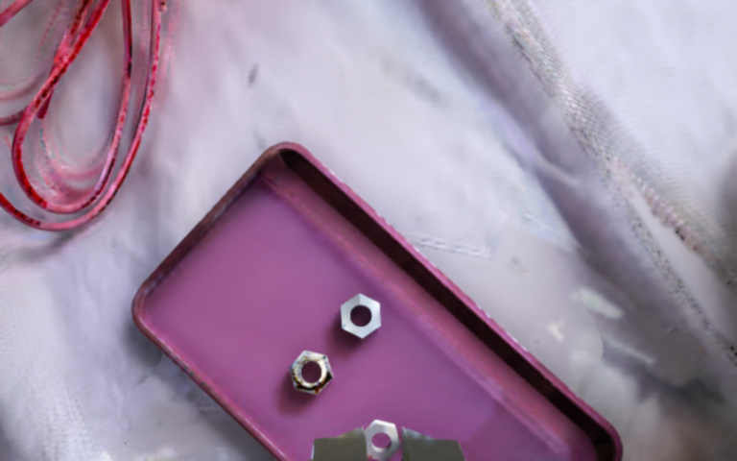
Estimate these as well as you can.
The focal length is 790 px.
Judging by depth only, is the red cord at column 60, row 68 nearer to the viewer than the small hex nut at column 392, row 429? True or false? False
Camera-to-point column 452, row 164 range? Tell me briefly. Roughly 282 mm.
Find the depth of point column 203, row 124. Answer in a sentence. That's 285 mm.
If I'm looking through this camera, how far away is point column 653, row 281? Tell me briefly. 260 mm, roughly.
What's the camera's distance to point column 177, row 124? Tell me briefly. Depth: 285 mm.
